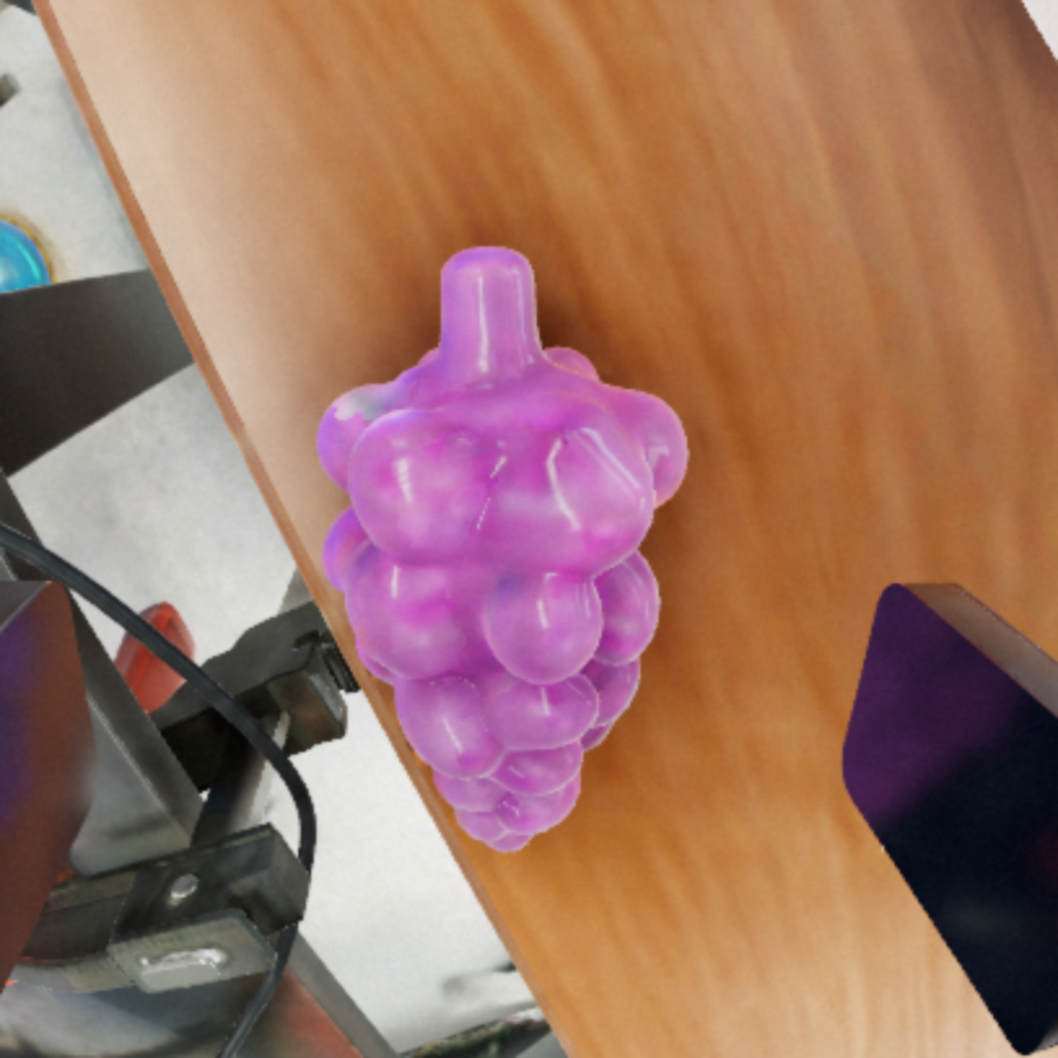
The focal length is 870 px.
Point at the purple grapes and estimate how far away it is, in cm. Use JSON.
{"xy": [496, 475], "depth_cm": 8.0}
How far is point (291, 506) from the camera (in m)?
0.121
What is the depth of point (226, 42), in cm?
10.1
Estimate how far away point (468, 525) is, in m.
0.082
